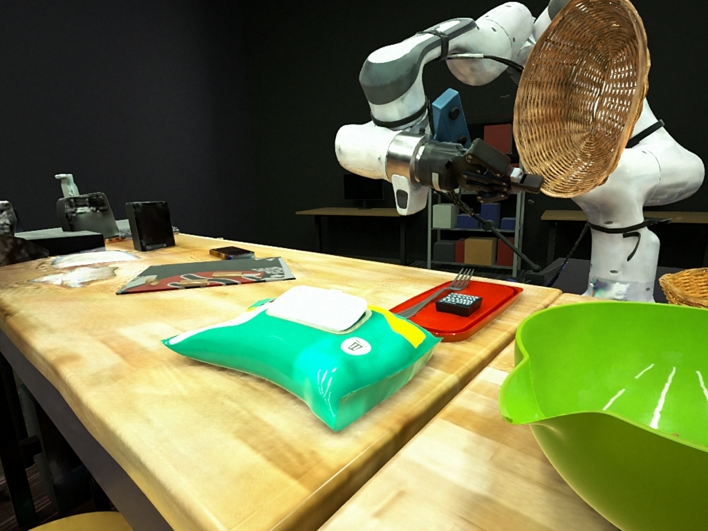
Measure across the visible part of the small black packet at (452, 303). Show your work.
Real size ≈ 5.7 cm
Edge pixels: (437, 301), (479, 308)
Apparent size = √((479 − 437)² + (308 − 301)²) = 43 px
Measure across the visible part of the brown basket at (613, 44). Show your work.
Real size ≈ 15.5 cm
Edge pixels: (520, 80), (642, 111)
Apparent size = √((642 − 520)² + (111 − 80)²) = 126 px
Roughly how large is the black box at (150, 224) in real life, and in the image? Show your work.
Real size ≈ 13.2 cm
Edge pixels: (146, 201), (155, 249)
Apparent size = √((155 − 146)² + (249 − 201)²) = 49 px
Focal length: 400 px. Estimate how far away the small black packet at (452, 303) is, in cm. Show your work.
Depth = focal length × real size / apparent size = 400 × 5.7 / 43 = 53.0 cm
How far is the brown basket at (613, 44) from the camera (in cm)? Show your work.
Depth = focal length × real size / apparent size = 400 × 15.5 / 126 = 49.2 cm
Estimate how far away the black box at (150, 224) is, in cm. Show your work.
Depth = focal length × real size / apparent size = 400 × 13.2 / 49 = 107.8 cm
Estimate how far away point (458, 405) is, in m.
0.326
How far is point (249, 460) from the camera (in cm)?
27.0
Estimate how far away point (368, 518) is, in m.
0.222
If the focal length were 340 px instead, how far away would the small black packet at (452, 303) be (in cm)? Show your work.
Depth = focal length × real size / apparent size = 340 × 5.7 / 43 = 45.1 cm
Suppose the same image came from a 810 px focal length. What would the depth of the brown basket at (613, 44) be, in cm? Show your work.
Depth = focal length × real size / apparent size = 810 × 15.5 / 126 = 99.6 cm
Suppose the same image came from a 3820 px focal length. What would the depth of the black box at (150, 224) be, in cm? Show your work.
Depth = focal length × real size / apparent size = 3820 × 13.2 / 49 = 1029.1 cm
